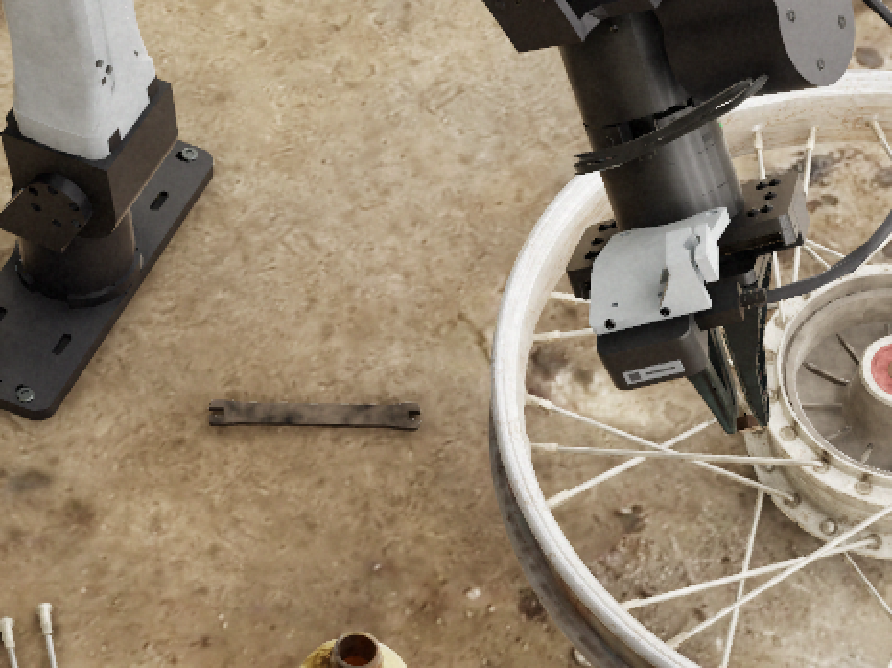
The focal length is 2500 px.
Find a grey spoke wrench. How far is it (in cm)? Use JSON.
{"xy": [392, 413], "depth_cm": 135.4}
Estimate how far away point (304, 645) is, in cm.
127.3
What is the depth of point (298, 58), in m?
1.51
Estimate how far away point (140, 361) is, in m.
1.37
